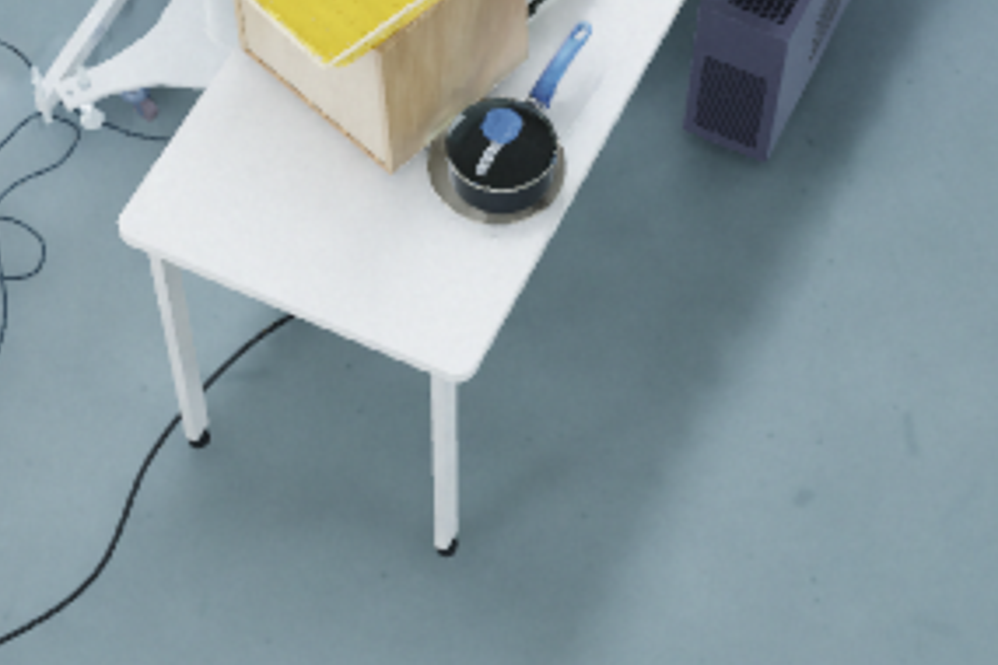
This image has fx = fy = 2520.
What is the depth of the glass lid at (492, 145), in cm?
385.9
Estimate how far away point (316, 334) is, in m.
4.632
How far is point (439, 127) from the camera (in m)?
3.972
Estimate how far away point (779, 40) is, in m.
4.581
